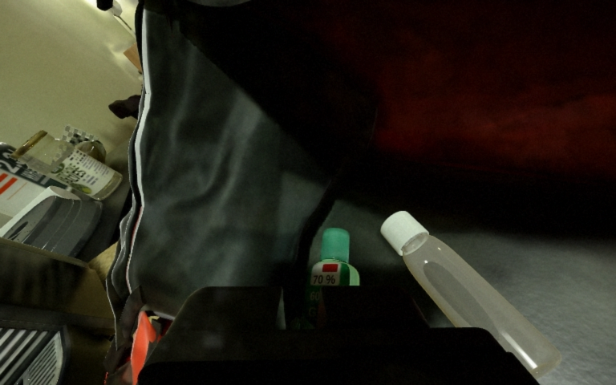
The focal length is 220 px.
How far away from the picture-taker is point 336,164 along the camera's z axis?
171mm

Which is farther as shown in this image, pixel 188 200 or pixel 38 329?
pixel 38 329

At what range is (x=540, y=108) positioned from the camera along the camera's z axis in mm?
125

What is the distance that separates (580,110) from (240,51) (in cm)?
18.9

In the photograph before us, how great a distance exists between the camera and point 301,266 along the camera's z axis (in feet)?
0.65

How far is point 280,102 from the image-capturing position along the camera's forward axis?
0.475ft

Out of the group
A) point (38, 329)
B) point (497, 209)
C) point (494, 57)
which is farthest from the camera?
point (38, 329)

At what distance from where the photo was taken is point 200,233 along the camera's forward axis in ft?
0.47

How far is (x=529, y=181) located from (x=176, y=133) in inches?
9.51

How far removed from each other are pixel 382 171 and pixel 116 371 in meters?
0.24

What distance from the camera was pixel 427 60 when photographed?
0.432 feet

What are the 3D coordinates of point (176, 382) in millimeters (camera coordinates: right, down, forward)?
(-22, 32, 38)

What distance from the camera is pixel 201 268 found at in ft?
0.45

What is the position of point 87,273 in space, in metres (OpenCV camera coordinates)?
(-0.335, 0.123, 0.340)

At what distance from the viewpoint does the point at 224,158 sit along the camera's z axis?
0.14 meters

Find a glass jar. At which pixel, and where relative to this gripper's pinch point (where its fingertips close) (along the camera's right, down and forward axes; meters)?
[97,178], offset (-0.542, -0.122, 0.437)

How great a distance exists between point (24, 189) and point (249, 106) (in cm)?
103.3

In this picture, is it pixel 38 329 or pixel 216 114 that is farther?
pixel 38 329
